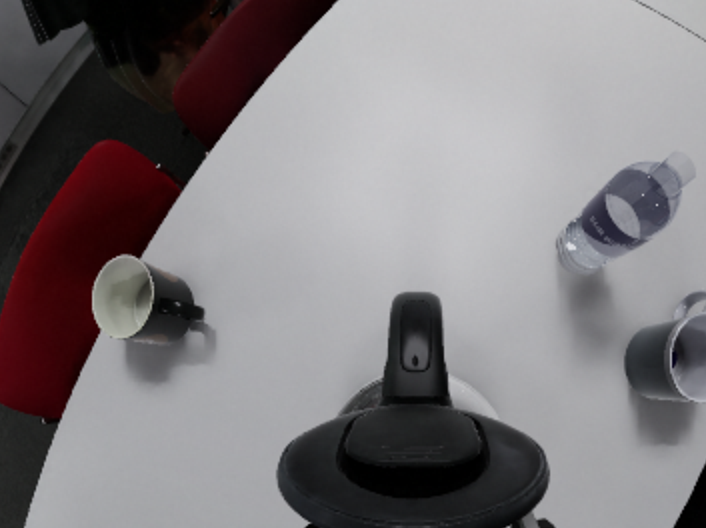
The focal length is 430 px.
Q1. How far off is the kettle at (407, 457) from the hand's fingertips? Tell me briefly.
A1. The fingertips are 2.8 cm from the kettle.

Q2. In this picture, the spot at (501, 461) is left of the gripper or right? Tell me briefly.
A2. Right, that's it.

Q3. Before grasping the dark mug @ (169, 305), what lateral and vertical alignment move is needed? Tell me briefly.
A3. The move is 24.9 cm left and 2.9 cm up.

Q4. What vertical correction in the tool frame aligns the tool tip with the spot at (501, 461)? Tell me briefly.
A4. Go 2.0 cm up.

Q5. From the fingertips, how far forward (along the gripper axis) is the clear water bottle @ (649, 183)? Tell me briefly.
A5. About 14.9 cm, forward only.

